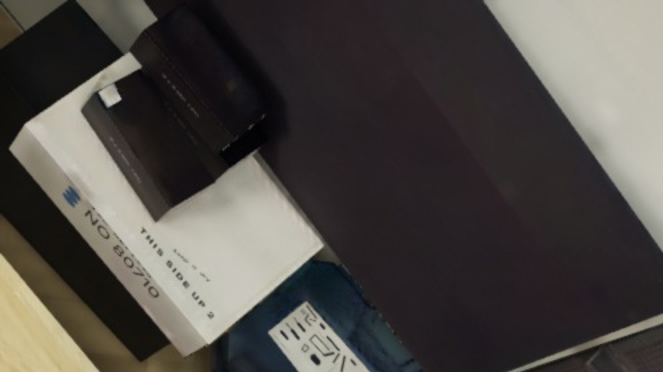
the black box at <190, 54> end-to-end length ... 0.2 m
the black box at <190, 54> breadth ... 0.1 m
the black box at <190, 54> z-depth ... 2.1 m
